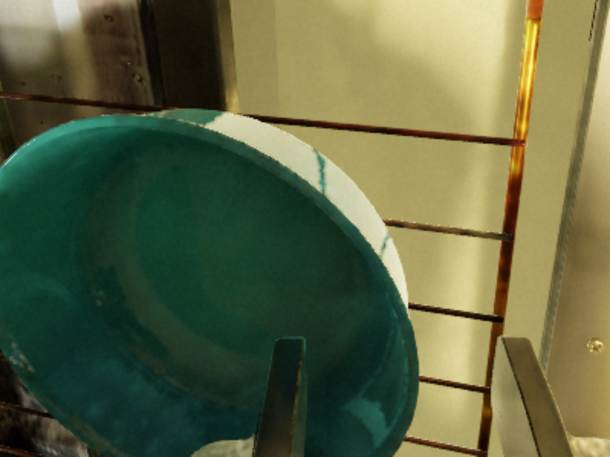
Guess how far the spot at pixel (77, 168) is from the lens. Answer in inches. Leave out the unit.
6.9
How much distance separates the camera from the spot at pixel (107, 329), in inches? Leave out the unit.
8.2
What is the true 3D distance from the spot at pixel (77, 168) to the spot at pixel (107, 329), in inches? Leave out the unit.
2.3
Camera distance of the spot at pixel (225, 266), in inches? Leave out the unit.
7.7
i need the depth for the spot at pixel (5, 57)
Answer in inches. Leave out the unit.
11.3
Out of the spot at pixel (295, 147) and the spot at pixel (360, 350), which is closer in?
spot at pixel (295, 147)
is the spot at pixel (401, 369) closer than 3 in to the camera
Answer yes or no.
No
